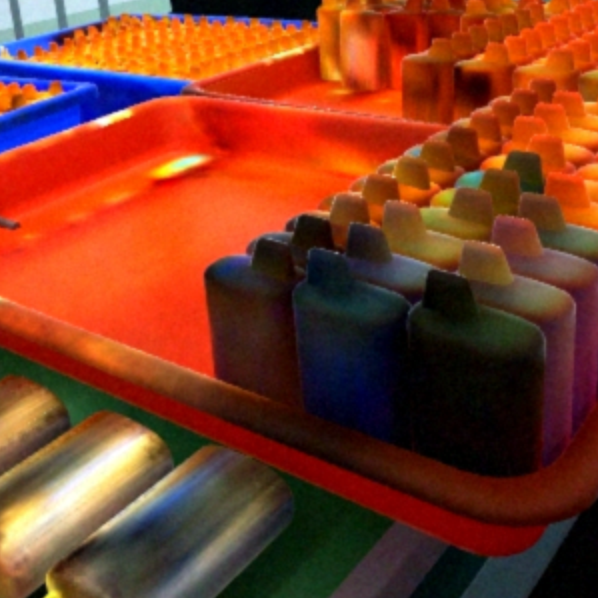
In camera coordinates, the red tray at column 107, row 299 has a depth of 18 inches.
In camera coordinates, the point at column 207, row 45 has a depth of 40 inches.
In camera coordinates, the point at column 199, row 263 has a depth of 19 inches.
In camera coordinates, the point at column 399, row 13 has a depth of 30 inches.
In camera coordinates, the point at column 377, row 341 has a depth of 11 inches.
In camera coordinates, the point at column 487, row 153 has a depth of 16 inches.
